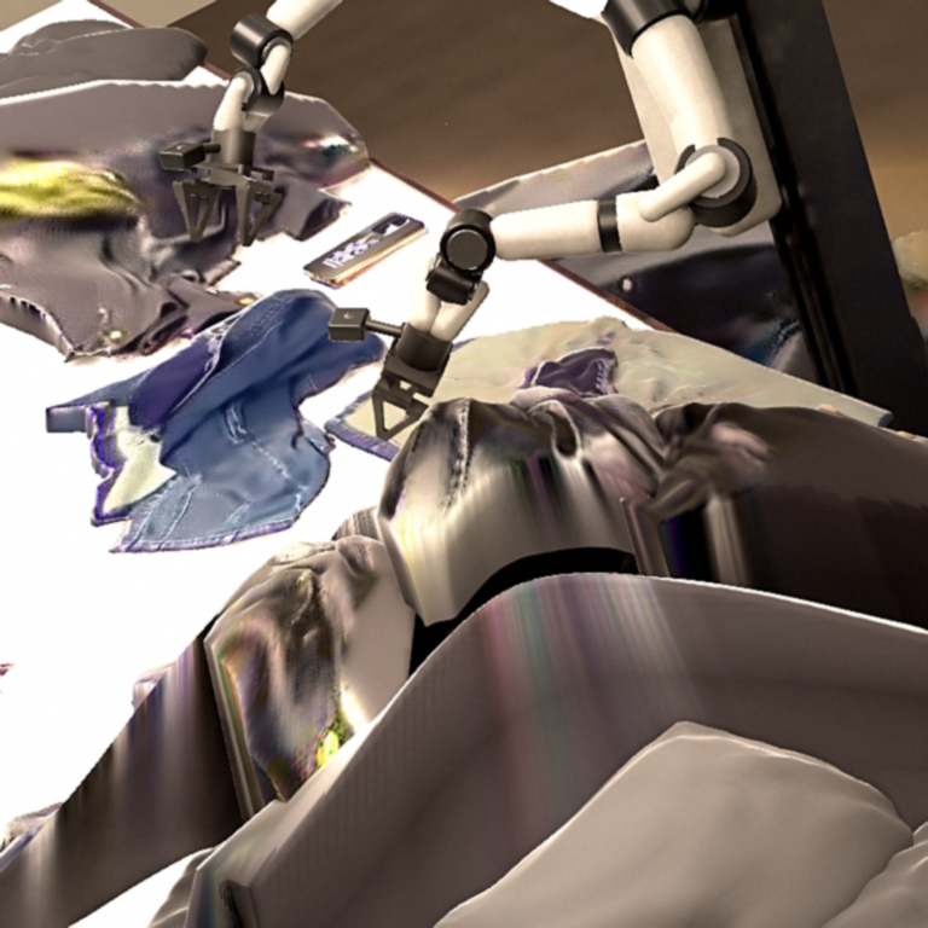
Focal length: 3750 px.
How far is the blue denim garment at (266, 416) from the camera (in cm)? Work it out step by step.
Real size ≈ 42.3 cm
Edges: (92, 506), (384, 357)
Apparent size = √((384 - 92)² + (506 - 357)²) = 328 px
Depth = focal length × real size / apparent size = 3750 × 42.3 / 328 = 483.6 cm
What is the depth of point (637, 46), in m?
4.23
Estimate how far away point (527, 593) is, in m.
3.58
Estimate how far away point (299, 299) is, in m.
4.82
